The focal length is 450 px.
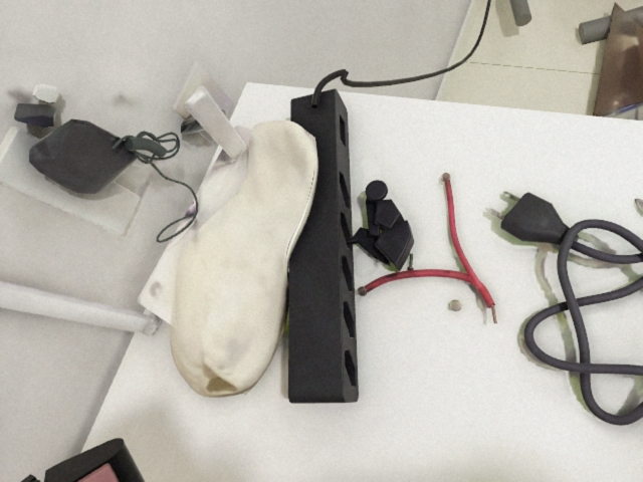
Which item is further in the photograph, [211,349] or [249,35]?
[249,35]

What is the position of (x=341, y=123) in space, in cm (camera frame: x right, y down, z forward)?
(1.8, -11.1, 42.5)

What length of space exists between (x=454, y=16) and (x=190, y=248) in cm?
104.4

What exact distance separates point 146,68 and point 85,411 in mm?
325

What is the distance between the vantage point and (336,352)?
333mm

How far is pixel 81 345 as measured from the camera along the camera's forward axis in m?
0.412

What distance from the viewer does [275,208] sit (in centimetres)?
37.0

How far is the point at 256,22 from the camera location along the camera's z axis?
1.656 feet

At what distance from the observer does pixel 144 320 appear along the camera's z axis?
0.423 meters

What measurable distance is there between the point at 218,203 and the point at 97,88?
0.443ft

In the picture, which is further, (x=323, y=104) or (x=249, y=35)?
(x=249, y=35)

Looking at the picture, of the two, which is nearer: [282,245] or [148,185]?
[282,245]

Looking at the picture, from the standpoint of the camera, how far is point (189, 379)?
39.3 centimetres

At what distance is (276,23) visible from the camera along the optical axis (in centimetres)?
53.6

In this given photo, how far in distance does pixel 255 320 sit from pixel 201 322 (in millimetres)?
47

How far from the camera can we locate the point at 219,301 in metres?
0.375

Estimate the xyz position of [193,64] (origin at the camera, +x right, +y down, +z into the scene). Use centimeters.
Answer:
(-12.4, -17.1, 43.9)
